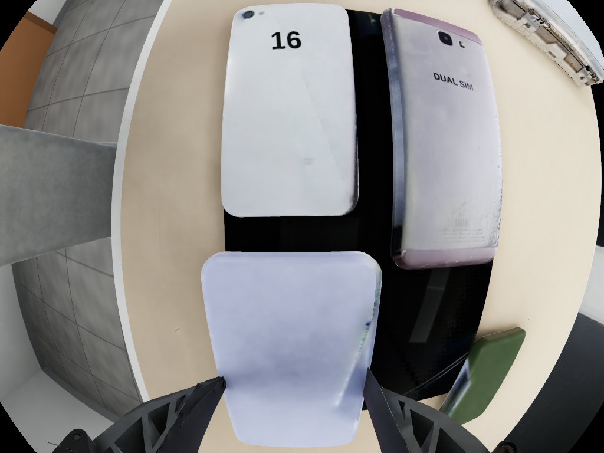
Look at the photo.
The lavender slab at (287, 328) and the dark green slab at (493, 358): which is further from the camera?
the dark green slab

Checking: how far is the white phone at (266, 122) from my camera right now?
0.095m

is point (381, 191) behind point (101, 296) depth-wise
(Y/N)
N

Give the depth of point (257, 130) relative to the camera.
0.096m

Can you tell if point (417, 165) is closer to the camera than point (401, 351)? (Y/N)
Y

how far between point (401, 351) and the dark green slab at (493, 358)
0.079m

